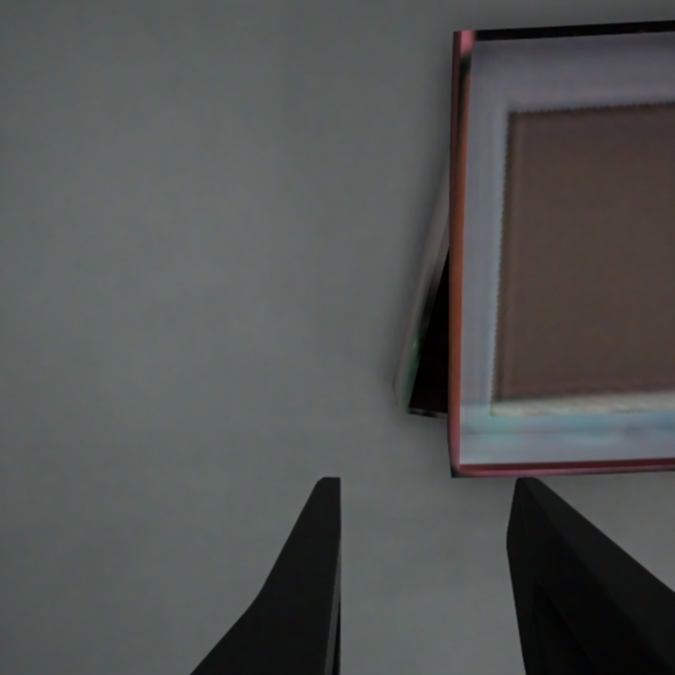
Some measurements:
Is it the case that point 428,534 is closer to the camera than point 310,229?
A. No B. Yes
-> A.
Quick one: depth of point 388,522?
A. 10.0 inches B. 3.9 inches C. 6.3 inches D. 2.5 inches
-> A.
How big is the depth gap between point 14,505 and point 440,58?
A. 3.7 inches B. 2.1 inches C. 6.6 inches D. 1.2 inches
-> B.
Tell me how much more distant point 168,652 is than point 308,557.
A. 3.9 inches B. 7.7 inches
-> B.
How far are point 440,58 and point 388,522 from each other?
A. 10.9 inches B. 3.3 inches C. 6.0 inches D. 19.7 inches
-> C.
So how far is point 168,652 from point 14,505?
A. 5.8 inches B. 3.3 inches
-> B.
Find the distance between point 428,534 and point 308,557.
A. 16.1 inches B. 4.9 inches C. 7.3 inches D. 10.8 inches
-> C.
